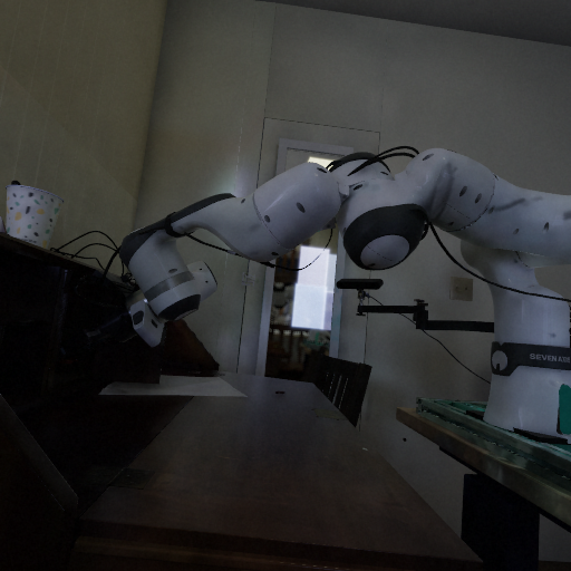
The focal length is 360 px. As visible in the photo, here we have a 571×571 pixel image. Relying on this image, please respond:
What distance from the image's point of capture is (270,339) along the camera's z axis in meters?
1.688

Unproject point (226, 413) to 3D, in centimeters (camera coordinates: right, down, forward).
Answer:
(-10.9, 23.9, 66.6)

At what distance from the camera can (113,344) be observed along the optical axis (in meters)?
0.821

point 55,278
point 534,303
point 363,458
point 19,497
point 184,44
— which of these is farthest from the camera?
point 184,44

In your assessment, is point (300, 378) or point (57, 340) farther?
point (300, 378)

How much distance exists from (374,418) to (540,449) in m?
1.279

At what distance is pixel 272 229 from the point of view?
52.1 centimetres

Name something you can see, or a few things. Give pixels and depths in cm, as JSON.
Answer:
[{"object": "white paper sheet", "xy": [180, 387], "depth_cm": 84.8}]

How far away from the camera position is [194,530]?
0.933 ft

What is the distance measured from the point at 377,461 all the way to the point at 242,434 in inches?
8.02

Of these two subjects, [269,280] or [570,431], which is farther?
[269,280]

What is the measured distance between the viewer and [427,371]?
1.741m

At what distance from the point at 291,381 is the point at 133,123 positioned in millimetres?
1314

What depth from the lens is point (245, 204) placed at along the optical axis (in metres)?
0.540

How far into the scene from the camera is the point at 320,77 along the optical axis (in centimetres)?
187.4

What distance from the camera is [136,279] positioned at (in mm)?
654

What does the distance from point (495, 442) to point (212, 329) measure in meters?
1.309

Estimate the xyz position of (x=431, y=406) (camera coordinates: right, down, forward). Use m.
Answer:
(0.316, 0.263, 0.774)
